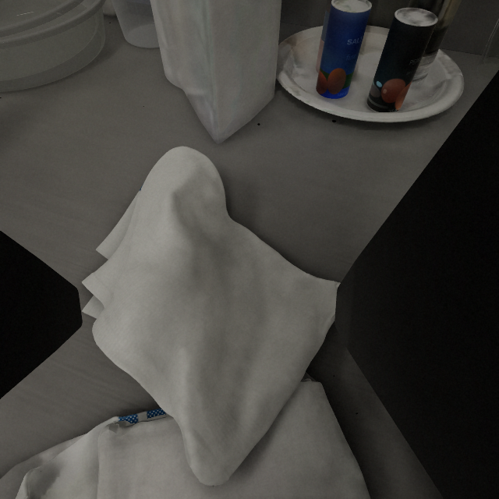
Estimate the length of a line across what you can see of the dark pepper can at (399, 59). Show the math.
True size: about 3.9 cm
Endpoints: (382, 52), (417, 67)
Size in the image = sqrt((417 - 382)^2 + (67 - 52)^2) = 38 px
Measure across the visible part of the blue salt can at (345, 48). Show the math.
True size: about 3.8 cm
Endpoints: (323, 44), (359, 51)
Size in the image = sqrt((359 - 323)^2 + (51 - 44)^2) = 37 px
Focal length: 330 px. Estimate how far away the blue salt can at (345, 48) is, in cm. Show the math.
Distance = focal length * true size / size in the image = 330 * 3.8 / 37 = 33.9 cm
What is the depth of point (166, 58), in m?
0.387
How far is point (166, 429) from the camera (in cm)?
18.1
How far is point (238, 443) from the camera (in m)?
0.160
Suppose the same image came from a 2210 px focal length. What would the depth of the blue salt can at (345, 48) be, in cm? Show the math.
Distance = focal length * true size / size in the image = 2210 * 3.8 / 37 = 227.0 cm
